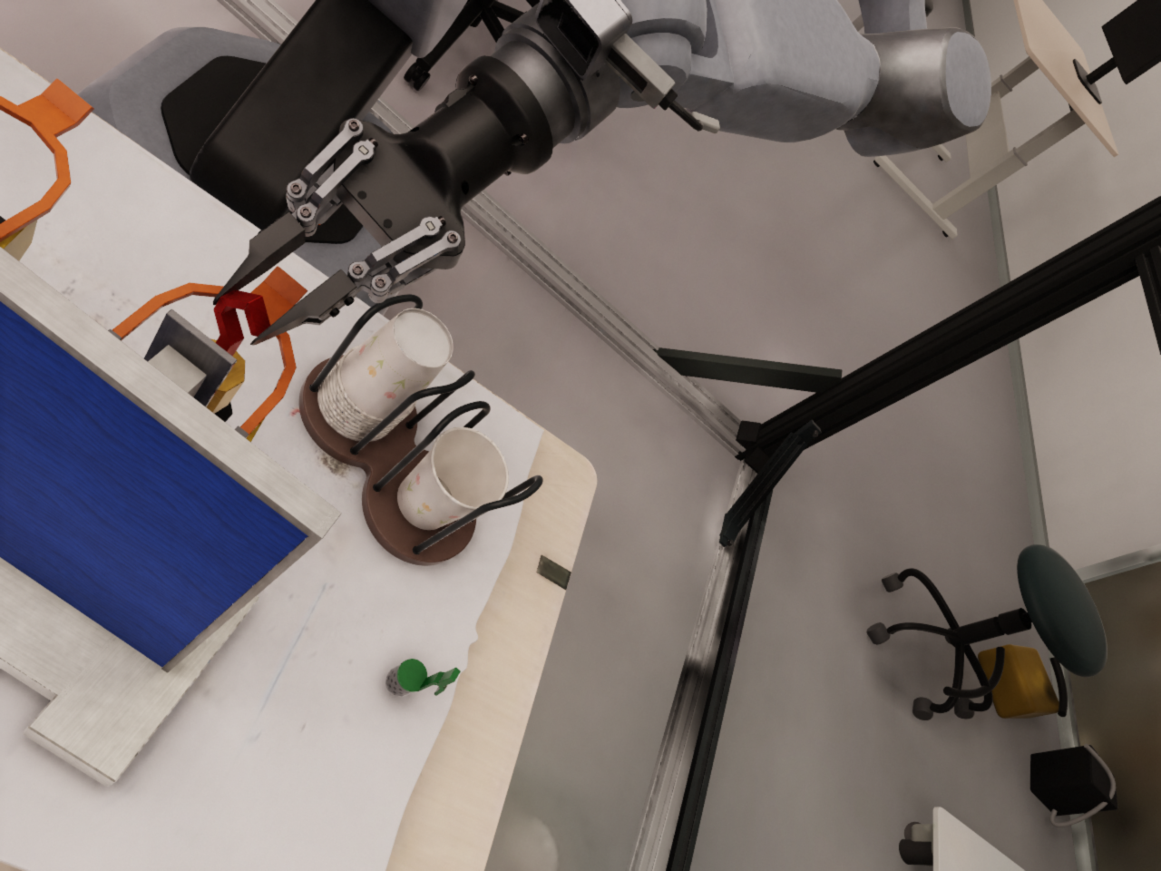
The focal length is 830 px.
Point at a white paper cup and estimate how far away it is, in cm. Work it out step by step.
Location: (468, 484)
Endpoints: (397, 500), (501, 452)
Size in pixels = √((501 - 397)² + (500 - 452)²) = 115 px
Physical size ≈ 9.9 cm
Distance from the camera = focal length × physical size / size in pixels = 830 × 9.9 / 115 = 71.5 cm
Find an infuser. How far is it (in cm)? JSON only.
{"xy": [418, 680], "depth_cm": 64.2}
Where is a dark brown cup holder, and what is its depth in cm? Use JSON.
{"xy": [380, 513], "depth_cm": 70.4}
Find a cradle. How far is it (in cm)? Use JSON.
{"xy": [203, 346], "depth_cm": 38.6}
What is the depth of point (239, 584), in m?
0.423
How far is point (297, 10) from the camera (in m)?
1.856
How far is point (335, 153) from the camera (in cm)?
43.7
